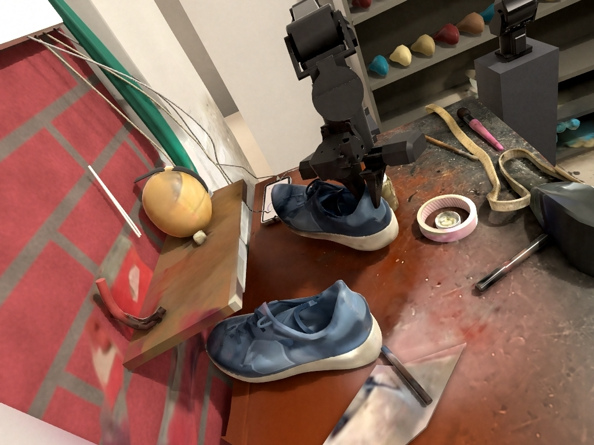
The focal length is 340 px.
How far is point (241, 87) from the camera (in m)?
1.92
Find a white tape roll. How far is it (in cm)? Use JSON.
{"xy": [428, 230], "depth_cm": 57.4}
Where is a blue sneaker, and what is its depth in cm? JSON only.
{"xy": [334, 220], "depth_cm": 57.6}
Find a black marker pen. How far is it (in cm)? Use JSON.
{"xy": [499, 272], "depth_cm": 47.9}
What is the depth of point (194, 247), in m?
0.54
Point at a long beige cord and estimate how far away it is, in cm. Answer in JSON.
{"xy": [472, 148], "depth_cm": 69.7}
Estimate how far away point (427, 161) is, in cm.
73.8
